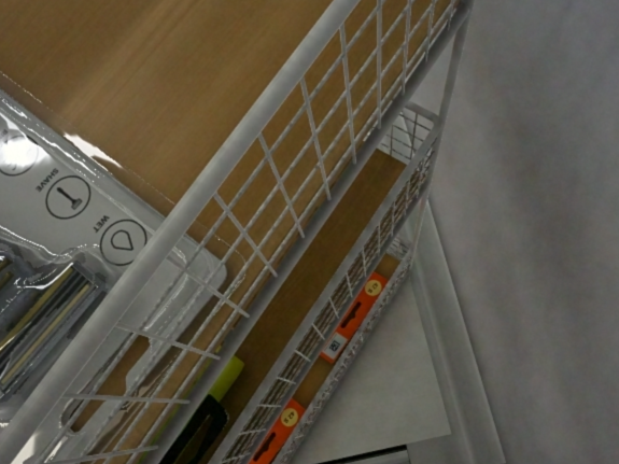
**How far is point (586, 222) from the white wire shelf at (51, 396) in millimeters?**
228

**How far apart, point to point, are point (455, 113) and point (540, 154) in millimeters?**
155

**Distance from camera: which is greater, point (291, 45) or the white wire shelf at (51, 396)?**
point (291, 45)

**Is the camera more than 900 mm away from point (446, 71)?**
no

